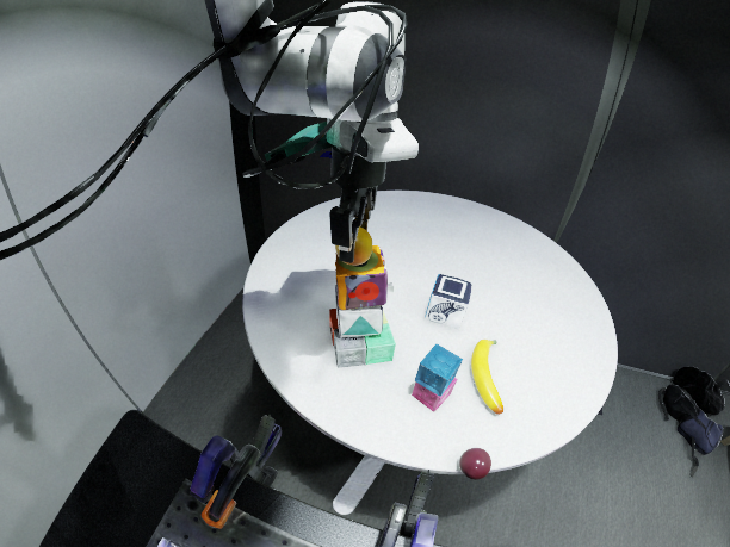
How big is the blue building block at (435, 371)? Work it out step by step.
Actual span ≈ 7.5 cm
Edge pixels: (426, 388), (449, 350)
Span in the image = √((449 - 426)² + (388 - 350)²) = 44 px
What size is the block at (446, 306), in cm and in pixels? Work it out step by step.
Actual span ≈ 10.6 cm
Edge pixels: (441, 323), (456, 277)
Span in the image = √((456 - 441)² + (323 - 277)²) = 48 px
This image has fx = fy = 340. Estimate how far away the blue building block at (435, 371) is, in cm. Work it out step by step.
Distance from the camera = focal length · actual span / span in the image = 340 · 7.5 / 44 = 58.0 cm
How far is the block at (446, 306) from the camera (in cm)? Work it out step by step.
Distance from the camera = focal length · actual span / span in the image = 340 · 10.6 / 48 = 75.1 cm
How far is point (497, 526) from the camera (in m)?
0.998
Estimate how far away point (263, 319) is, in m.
0.711
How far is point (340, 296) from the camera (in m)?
0.548
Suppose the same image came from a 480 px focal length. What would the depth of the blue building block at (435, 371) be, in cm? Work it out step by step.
Distance from the camera = focal length · actual span / span in the image = 480 · 7.5 / 44 = 81.8 cm
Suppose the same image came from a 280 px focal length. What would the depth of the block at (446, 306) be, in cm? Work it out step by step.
Distance from the camera = focal length · actual span / span in the image = 280 · 10.6 / 48 = 61.8 cm
